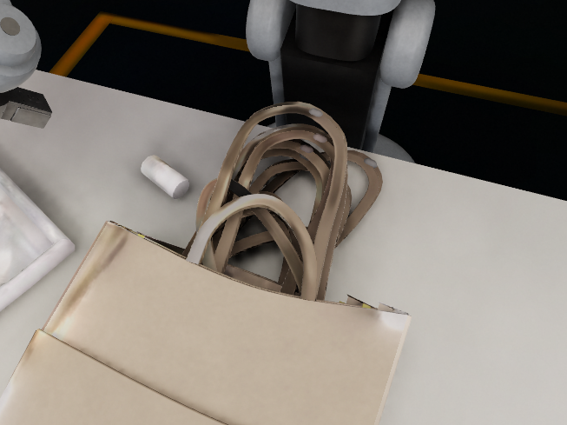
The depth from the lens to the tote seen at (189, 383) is 50 cm.
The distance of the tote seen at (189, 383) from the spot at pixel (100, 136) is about 47 cm.
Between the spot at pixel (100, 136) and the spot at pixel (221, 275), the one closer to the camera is the spot at pixel (221, 275).
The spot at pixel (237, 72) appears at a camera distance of 192 cm.
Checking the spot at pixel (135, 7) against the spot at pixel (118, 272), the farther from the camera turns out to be the spot at pixel (135, 7).
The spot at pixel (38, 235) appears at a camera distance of 69 cm.
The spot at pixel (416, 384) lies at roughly 61 cm from the camera.
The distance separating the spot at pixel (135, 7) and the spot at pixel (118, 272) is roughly 198 cm.
